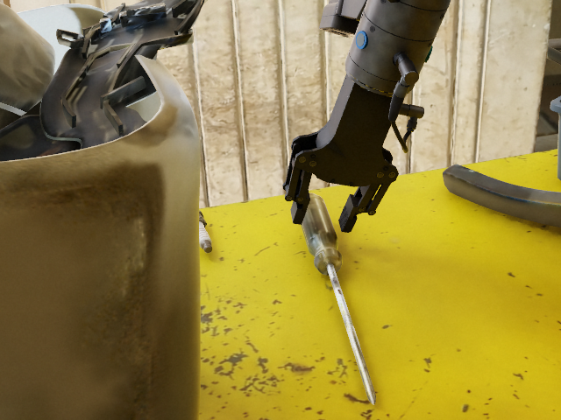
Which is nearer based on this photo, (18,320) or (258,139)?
(18,320)

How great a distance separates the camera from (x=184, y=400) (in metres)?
0.436

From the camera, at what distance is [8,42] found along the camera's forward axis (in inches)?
17.04

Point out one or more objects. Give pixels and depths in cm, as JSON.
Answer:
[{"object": "screwdriver", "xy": [329, 256], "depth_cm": 68.2}]

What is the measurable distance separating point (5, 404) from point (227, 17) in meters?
1.099

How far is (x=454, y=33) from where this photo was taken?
140.4 centimetres

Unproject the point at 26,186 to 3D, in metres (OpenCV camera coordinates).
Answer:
(-0.106, -0.010, 0.343)

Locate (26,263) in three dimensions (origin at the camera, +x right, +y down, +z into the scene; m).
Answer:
(-0.111, 0.024, 0.360)

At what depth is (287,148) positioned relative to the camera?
4.963 feet

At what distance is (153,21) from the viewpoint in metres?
0.463

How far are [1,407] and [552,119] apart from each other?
2146mm

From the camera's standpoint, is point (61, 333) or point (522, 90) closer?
point (61, 333)

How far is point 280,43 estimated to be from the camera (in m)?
1.420

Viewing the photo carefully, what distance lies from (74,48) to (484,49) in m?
1.085

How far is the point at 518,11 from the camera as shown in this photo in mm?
1378

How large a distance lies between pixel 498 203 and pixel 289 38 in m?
0.734

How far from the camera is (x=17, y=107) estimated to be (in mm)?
426

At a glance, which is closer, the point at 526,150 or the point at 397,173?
the point at 397,173
